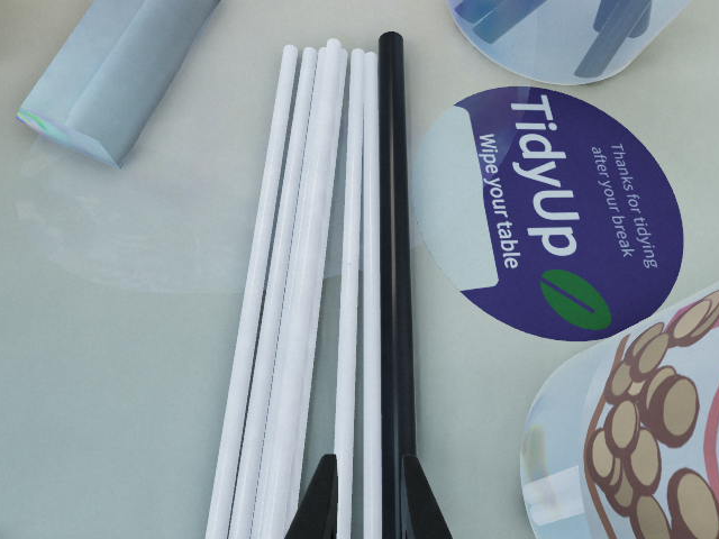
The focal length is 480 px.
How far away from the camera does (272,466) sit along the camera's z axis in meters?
0.142

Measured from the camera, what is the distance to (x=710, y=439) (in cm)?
7.7

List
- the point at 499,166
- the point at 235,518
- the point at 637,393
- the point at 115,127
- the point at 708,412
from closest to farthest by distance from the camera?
the point at 708,412, the point at 637,393, the point at 235,518, the point at 115,127, the point at 499,166

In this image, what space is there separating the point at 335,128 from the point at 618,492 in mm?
152

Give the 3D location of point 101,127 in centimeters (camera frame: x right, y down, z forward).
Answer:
(-9.0, -4.9, 17.0)

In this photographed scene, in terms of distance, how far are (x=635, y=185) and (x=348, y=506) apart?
0.176 meters

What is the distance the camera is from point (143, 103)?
7.25 inches

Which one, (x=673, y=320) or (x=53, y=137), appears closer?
(x=673, y=320)

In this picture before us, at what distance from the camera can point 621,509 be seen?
0.323 feet

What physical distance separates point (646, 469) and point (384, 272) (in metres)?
0.098

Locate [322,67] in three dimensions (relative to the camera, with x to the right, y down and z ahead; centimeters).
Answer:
(-1.5, -8.4, 20.1)

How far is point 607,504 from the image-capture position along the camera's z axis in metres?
0.104

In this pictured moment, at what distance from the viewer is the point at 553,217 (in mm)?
196

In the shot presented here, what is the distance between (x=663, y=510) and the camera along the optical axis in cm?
8.6

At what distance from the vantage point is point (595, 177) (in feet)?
0.675

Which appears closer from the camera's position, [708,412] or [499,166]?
[708,412]

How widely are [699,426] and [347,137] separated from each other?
0.499ft
